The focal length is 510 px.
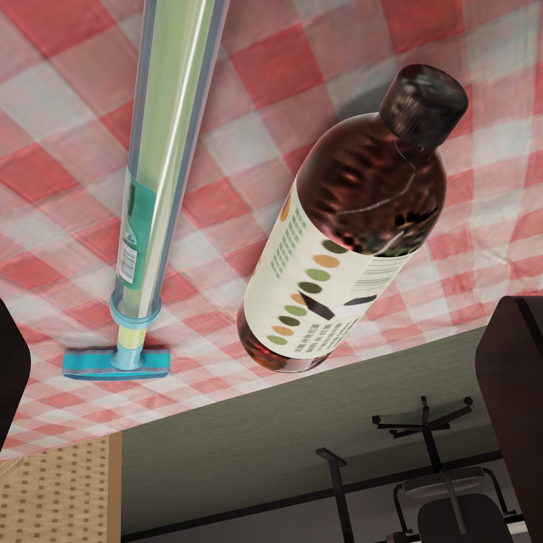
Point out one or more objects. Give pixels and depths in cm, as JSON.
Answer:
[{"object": "dark brown bottle", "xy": [326, 285], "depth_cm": 23.6}, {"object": "yellow green rod", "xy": [177, 36], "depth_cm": 16.0}]

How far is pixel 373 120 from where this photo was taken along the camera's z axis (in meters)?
0.202

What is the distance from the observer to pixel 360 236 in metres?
0.209

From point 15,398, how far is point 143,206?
0.141 metres

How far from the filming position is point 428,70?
0.190 meters

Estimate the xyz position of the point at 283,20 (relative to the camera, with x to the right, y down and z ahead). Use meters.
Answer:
(0.005, -0.095, 0.193)

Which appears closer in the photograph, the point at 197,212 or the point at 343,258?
the point at 343,258

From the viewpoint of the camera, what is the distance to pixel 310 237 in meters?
0.222

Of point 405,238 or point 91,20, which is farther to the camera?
point 405,238

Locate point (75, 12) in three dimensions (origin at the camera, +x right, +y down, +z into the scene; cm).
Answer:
(-6.9, -9.1, 17.9)

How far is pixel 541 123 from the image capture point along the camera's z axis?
0.259 meters

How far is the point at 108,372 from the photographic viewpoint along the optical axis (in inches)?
14.85

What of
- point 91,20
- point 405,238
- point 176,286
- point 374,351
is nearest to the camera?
point 91,20

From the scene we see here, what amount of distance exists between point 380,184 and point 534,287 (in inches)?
11.00

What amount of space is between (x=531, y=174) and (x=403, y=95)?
0.491ft

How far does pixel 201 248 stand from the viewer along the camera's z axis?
0.999 ft

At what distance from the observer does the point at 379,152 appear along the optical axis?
0.197m

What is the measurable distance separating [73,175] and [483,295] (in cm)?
32.1
